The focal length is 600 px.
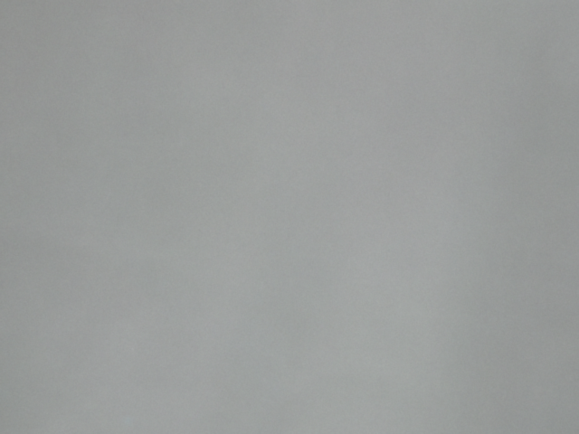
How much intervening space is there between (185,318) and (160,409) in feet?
0.199

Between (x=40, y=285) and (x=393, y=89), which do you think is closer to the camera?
(x=40, y=285)

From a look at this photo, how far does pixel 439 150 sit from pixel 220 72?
0.539 feet

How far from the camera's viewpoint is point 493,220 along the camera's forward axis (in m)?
0.433

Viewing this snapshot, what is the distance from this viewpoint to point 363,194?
0.422 meters

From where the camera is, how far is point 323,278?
0.415 metres

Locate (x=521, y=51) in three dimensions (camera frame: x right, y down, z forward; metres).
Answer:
(0.172, -0.123, 0.445)

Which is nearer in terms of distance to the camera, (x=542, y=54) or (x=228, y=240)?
(x=228, y=240)

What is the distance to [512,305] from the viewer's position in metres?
0.431

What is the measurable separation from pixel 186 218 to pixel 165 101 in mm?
81

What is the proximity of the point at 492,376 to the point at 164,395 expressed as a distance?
0.748ft

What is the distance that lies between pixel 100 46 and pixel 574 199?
0.353 meters

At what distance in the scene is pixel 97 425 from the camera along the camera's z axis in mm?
389

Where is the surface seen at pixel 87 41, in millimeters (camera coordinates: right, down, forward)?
(-136, -118, 404)

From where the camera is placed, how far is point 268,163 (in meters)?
0.415

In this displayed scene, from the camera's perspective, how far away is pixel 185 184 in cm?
40.6

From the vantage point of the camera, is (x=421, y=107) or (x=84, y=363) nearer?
(x=84, y=363)

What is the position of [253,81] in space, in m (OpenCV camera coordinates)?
(-0.025, -0.094, 0.417)

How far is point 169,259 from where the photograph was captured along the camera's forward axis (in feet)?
1.318

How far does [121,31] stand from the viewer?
40.8cm

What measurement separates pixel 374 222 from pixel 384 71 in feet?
0.356
